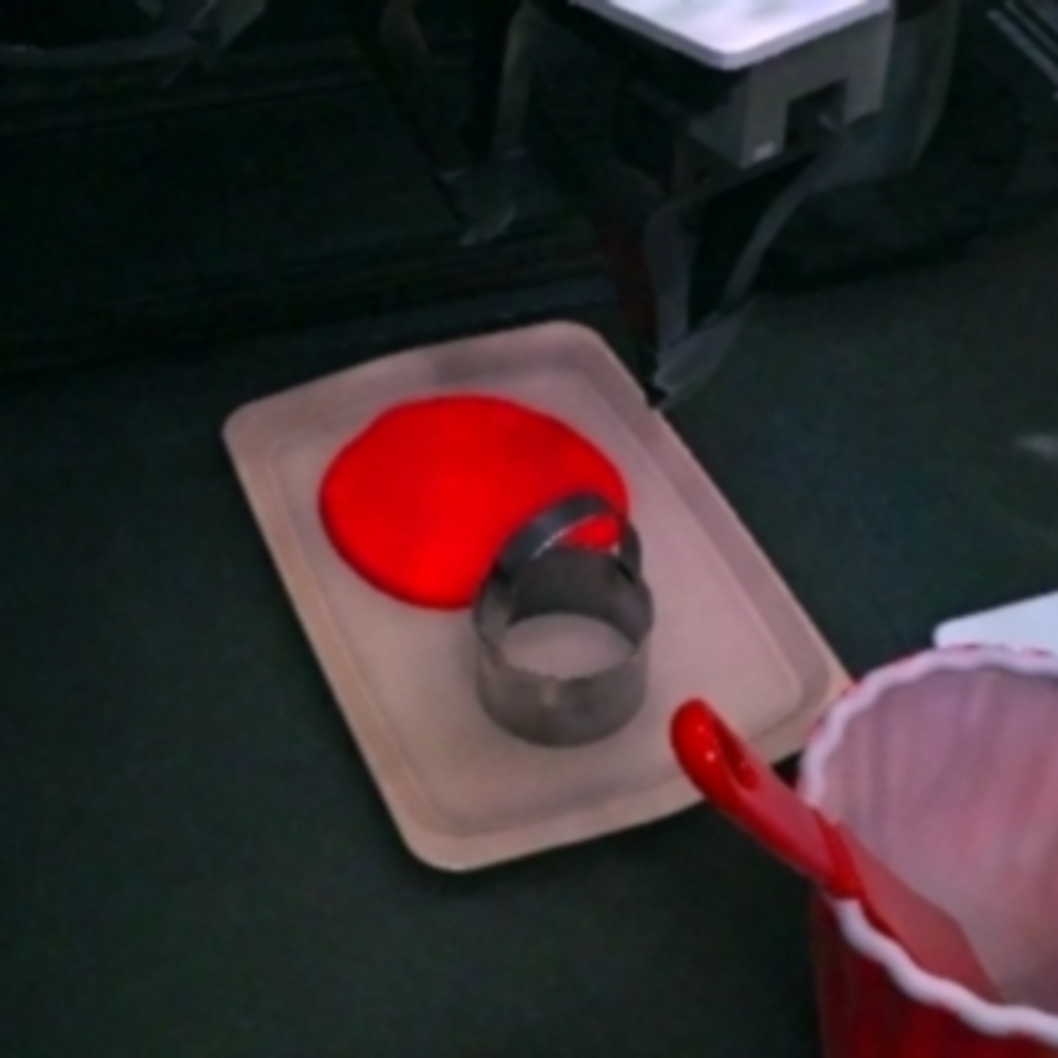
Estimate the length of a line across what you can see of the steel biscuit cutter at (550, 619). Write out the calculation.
Physical size ≈ 5.7 cm
Endpoints: (472, 619), (654, 619)
Apparent size = 654 - 472 = 182 px
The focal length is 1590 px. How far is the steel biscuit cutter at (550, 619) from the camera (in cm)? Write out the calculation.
Depth = focal length · physical size / apparent size = 1590 · 5.7 / 182 = 49.8 cm
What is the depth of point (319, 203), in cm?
69.2
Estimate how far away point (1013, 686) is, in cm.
38.3
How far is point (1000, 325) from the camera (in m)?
0.647
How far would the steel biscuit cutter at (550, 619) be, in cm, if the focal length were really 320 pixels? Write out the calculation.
Depth = focal length · physical size / apparent size = 320 · 5.7 / 182 = 10.0 cm
